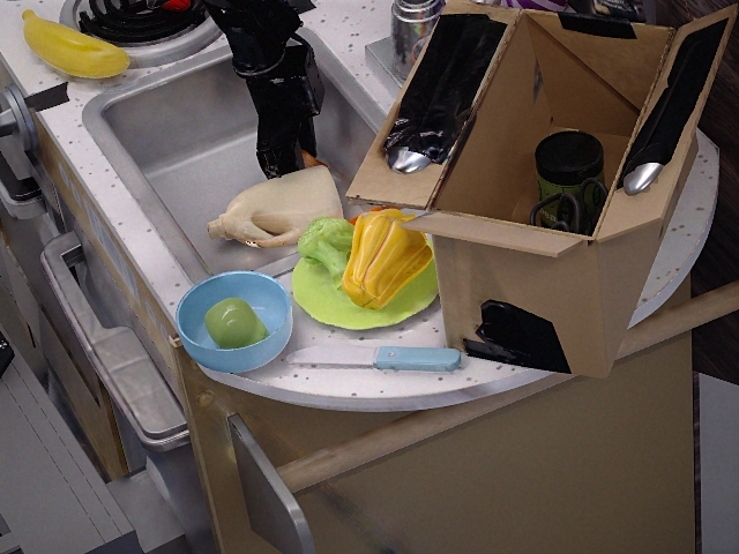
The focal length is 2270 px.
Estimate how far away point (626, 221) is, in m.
1.333
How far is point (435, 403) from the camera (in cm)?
143.1
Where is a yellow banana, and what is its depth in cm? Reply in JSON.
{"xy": [77, 52], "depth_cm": 168.6}
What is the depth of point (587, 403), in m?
1.730
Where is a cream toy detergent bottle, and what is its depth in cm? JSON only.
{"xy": [265, 216], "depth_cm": 162.4}
